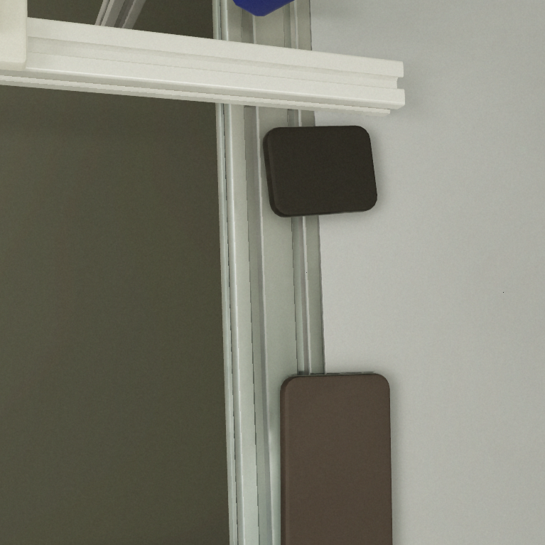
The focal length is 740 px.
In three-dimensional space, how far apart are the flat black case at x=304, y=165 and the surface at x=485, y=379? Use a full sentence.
Between the flat black case at x=304, y=165 and the surface at x=485, y=379, the distance is 20.3 cm.

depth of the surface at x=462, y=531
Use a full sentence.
Measured from the camera, the surface at x=462, y=531 is 50.8 cm away.

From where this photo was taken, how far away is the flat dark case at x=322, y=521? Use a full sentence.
The camera sees the flat dark case at x=322, y=521 at a depth of 46.0 cm.

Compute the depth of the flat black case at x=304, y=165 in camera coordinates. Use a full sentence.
The distance between the lens and the flat black case at x=304, y=165 is 47.5 cm.

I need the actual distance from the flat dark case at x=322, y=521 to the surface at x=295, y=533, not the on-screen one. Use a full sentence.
The estimated distance from the surface at x=295, y=533 to the flat dark case at x=322, y=521 is 1.9 cm.

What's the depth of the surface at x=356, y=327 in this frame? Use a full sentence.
The distance from the camera to the surface at x=356, y=327 is 49.1 cm.

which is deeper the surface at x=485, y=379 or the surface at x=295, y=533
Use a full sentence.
Given the surface at x=485, y=379 and the surface at x=295, y=533, the farther one from the lens is the surface at x=485, y=379.

